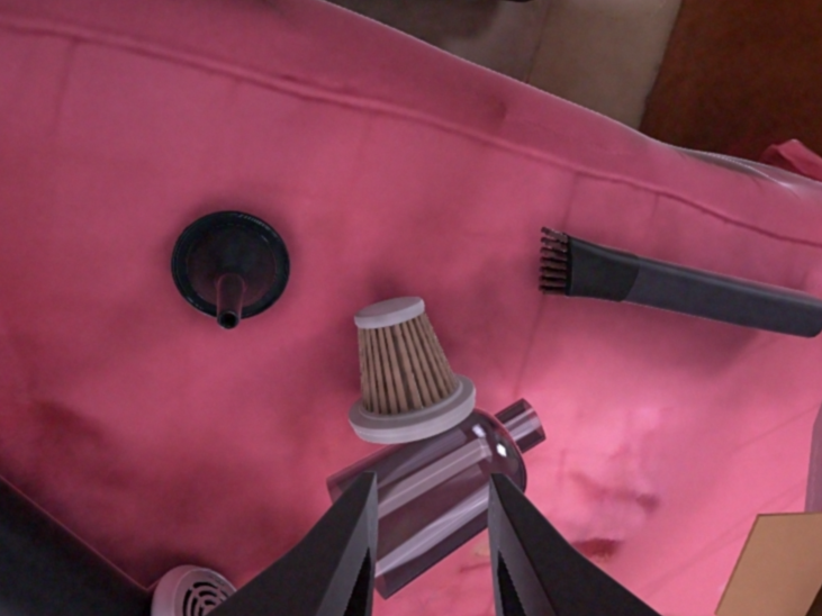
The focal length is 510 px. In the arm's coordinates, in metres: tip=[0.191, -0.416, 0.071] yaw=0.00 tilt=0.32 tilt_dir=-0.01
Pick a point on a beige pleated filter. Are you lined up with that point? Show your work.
Beige pleated filter: pixel (402, 350)
Going straight down, the gripper lands at: (344, 309)
Offset right in the picture ~ 0.014 m
Offset up in the picture ~ -0.005 m
Picture right, in the arm's axes = (cos(yaw), sin(yaw)) = (cos(0.00), sin(0.00)) = (1.000, 0.000)
Picture up, in the arm's axes = (-sin(yaw), cos(yaw)) = (0.000, 1.000)
Move = offset right * picture right + offset up * picture up = 0.014 * (1.000, 0.000) + (-0.005) * (0.000, 1.000) = (0.014, -0.005) m
Goal = tip + move = (0.191, -0.416) + (0.014, -0.005) = (0.205, -0.421) m
Length of the move = sqrt(0.014**2 + (-0.005)**2) = 0.015 m
Lined up (within 0.02 m)? 0.015 < 0.02, so yes
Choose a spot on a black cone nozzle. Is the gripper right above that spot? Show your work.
Black cone nozzle: pixel (216, 250)
Going straight down, the gripper lands at: (344, 309)
Offset right in the picture ~ -0.044 m
Offset up in the picture ~ 0.033 m
Picture right, in the arm's axes = (cos(yaw), sin(yaw)) = (cos(0.00), sin(0.00)) = (1.000, 0.000)
Picture up, in the arm's axes = (-sin(yaw), cos(yaw)) = (0.000, 1.000)
Move = offset right * picture right + offset up * picture up = -0.044 * (1.000, 0.000) + 0.033 * (0.000, 1.000) = (-0.044, 0.033) m
Goal = tip + move = (0.191, -0.416) + (-0.044, 0.033) = (0.147, -0.383) m
Length of the move = sqrt((-0.044)**2 + 0.033**2) = 0.055 m
Lined up (within 0.02 m)? 0.055 >= 0.02, so no
